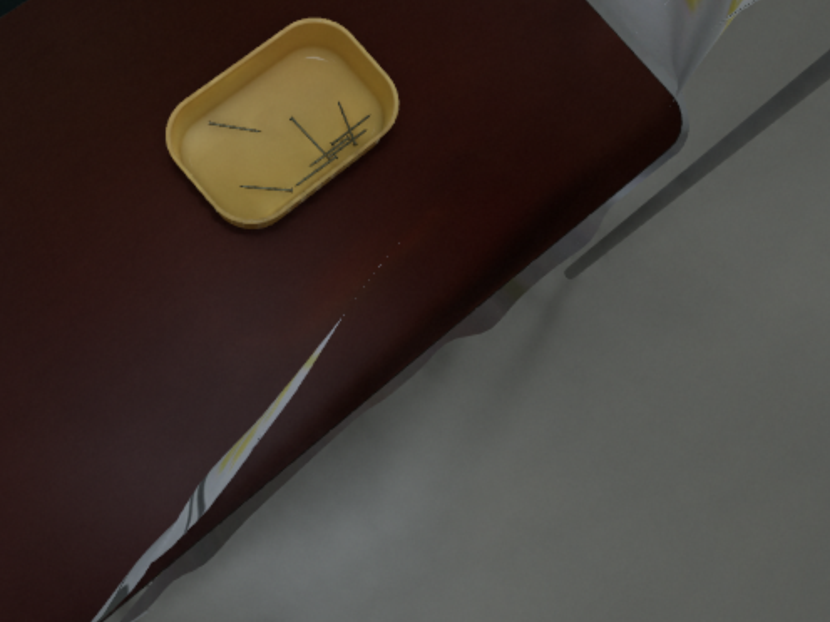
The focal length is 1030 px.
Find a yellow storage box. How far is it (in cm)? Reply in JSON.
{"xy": [308, 87], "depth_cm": 119.1}
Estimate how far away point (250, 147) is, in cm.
116.4
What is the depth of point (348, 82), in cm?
119.8
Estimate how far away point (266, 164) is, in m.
1.162
